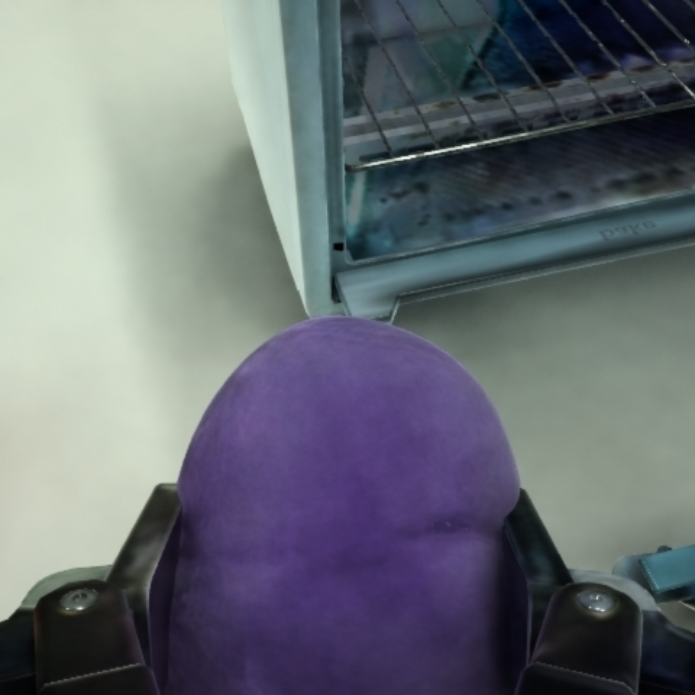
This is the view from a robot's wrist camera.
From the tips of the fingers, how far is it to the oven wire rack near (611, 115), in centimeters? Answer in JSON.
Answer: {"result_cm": 22.5}
